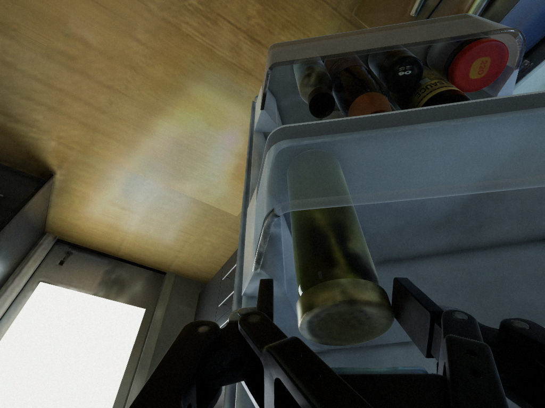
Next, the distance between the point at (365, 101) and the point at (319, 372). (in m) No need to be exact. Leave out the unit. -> 0.29
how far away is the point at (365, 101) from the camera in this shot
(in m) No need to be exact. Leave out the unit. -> 0.31
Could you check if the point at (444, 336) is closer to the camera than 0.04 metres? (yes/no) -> No.
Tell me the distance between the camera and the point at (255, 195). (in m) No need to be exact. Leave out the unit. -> 0.27
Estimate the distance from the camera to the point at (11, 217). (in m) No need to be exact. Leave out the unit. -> 1.47
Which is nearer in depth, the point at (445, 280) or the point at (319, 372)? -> point at (319, 372)
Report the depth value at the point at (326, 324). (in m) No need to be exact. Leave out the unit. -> 0.15
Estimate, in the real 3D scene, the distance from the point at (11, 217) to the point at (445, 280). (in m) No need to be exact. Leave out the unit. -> 1.90
